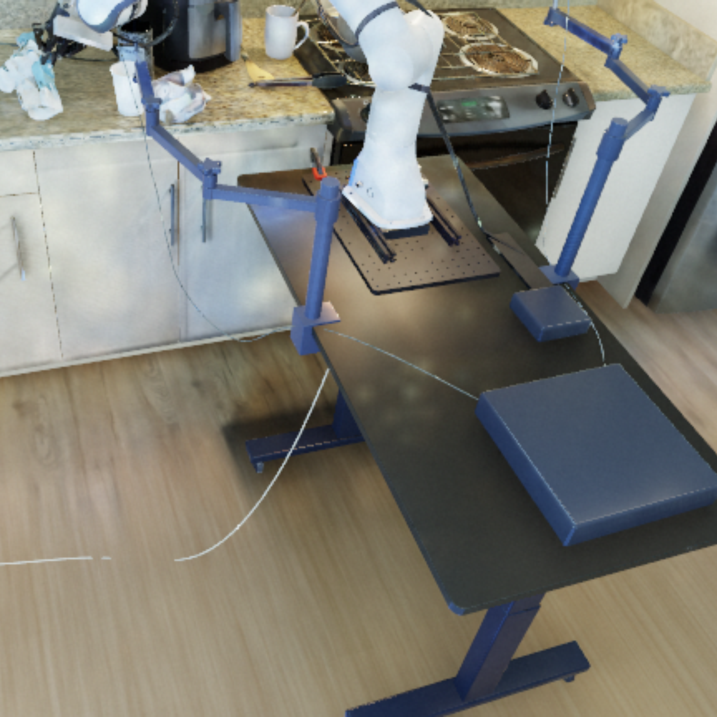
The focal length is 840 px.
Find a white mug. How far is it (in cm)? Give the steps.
Pixel: (282, 47)
Opposite edges: (286, 6), (286, 58)
Span in the image = 58 − 6 = 52 px
Physical span ≈ 14.3 cm
Depth = focal length × physical span / span in the image = 840 × 14.3 / 52 = 231.0 cm
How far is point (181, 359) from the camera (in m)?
2.71
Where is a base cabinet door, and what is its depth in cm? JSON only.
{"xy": [10, 253], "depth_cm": 219.3}
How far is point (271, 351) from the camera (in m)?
2.77
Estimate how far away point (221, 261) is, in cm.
245.0
